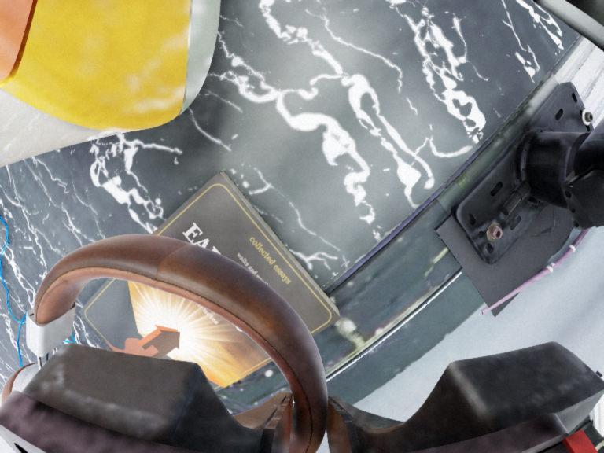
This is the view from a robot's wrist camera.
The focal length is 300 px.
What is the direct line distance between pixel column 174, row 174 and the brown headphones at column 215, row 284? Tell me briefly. Estimated: 151 mm.
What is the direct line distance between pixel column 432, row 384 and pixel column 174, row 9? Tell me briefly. Estimated: 370 mm.
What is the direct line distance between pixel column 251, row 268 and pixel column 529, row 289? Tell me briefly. Estimated: 283 mm.
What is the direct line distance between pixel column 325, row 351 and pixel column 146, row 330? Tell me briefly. Estimated: 164 mm.
